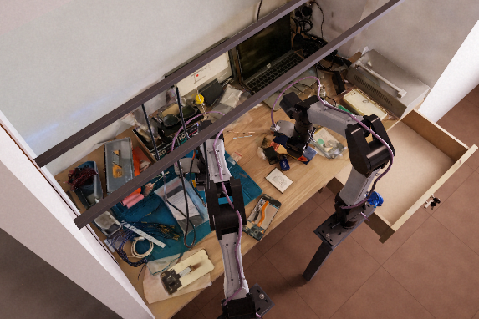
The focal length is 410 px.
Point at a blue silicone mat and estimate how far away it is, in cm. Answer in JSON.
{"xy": [134, 213], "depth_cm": 136.6}
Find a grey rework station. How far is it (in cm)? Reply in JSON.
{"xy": [376, 73], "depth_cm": 157.3}
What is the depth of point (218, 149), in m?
1.108
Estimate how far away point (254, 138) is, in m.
1.518
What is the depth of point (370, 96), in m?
1.602
